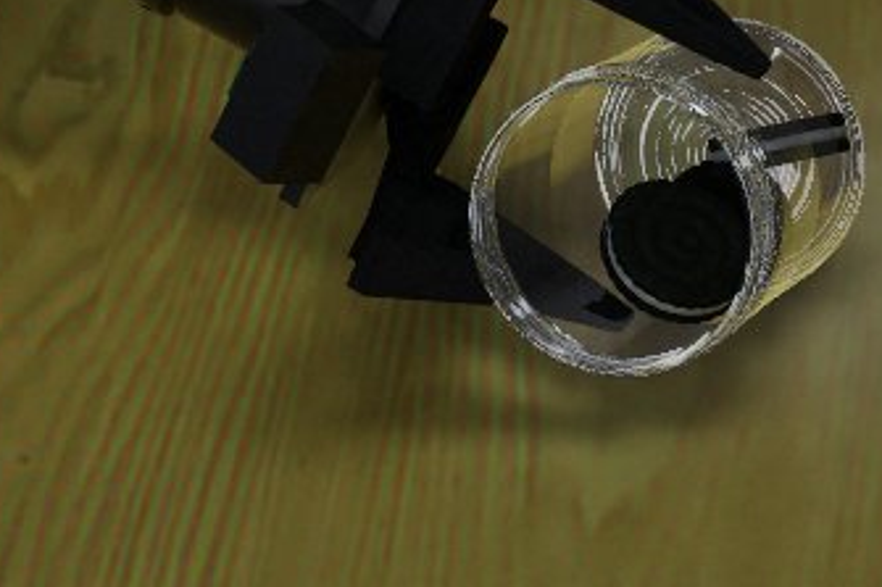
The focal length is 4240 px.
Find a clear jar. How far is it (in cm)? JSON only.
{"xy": [630, 135], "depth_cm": 125.9}
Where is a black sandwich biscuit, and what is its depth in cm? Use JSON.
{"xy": [659, 225], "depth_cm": 121.0}
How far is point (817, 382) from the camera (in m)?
1.274
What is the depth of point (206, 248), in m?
1.302
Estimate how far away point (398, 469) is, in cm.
126.2
